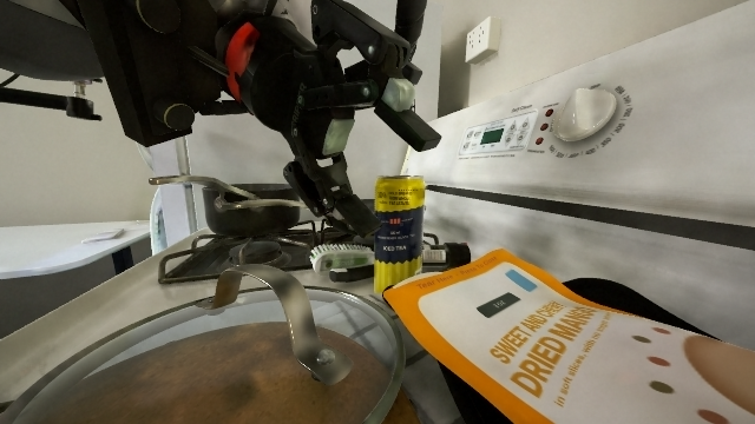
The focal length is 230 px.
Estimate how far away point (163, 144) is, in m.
0.55
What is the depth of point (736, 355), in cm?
9.7
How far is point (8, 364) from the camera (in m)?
0.18
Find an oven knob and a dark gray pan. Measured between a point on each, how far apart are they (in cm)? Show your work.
Oven knob: pixel (584, 110), depth ≈ 23.1 cm
Dark gray pan: pixel (276, 203), depth ≈ 29.1 cm
Offset across the image ≈ 34.3 cm
Depth offset = 29.1 − 23.1 = 6.0 cm
Distance = √(offset across the image² + depth offset²) = √(34.3² + 6.0²) = 34.8 cm
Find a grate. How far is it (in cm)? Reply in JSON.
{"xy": [242, 256], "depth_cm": 34.0}
